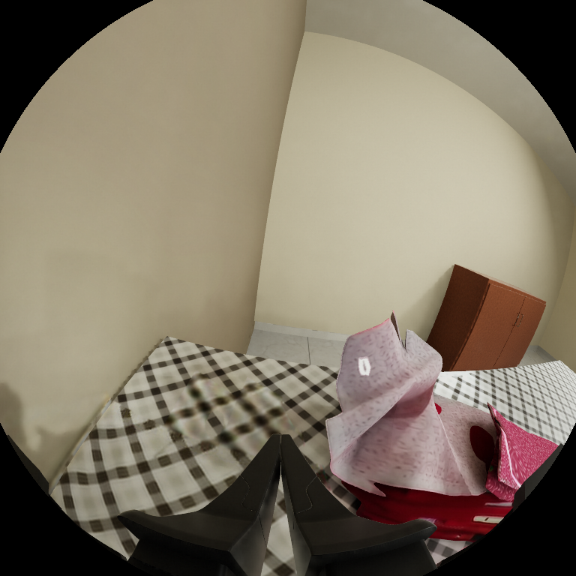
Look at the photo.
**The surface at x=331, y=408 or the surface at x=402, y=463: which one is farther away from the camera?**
the surface at x=331, y=408

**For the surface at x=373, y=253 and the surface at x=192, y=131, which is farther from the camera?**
the surface at x=373, y=253

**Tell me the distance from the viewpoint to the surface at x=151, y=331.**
about 0.262m

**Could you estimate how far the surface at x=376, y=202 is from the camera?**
about 1.440m

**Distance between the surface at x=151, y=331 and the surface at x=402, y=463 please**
about 0.319m

